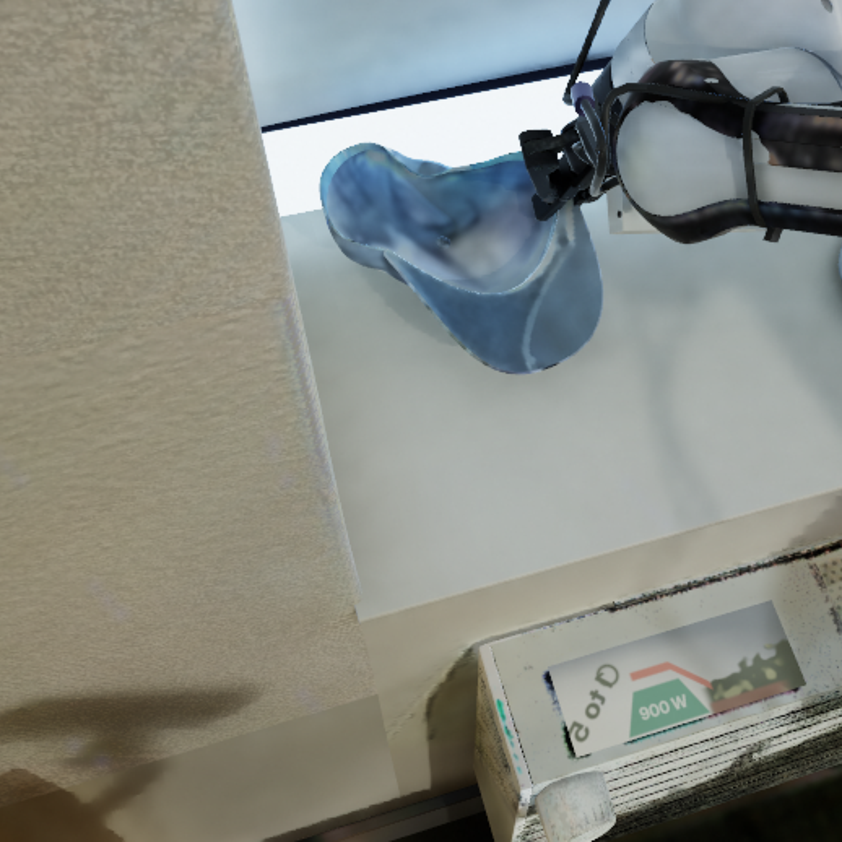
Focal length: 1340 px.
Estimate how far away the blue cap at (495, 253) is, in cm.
103.0
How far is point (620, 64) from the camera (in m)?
0.866
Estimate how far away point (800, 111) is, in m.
0.667
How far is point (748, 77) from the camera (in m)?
0.725
